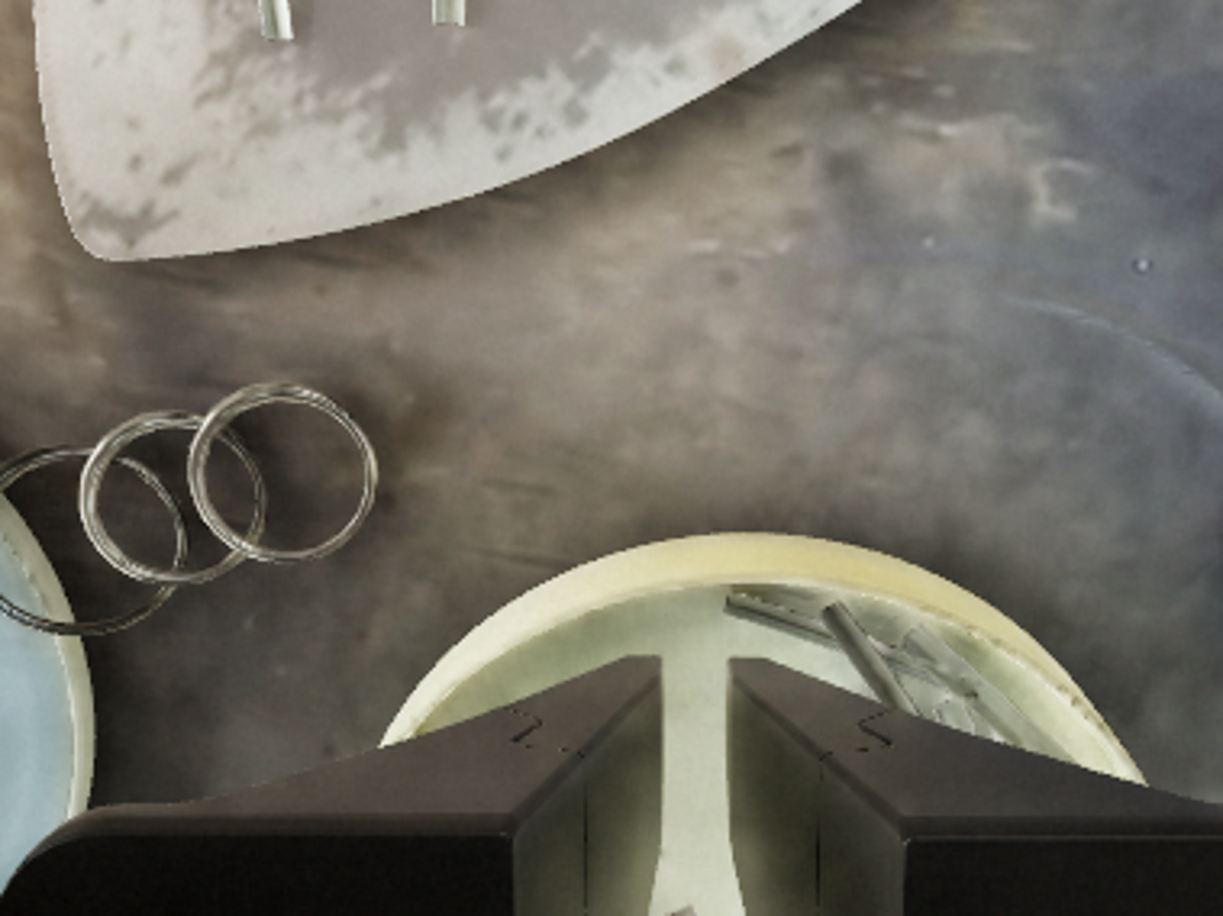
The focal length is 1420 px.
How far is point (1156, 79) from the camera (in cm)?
16.6
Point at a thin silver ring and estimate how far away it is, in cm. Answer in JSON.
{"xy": [233, 540], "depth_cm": 17.2}
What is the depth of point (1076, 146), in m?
0.17
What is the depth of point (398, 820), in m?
0.08
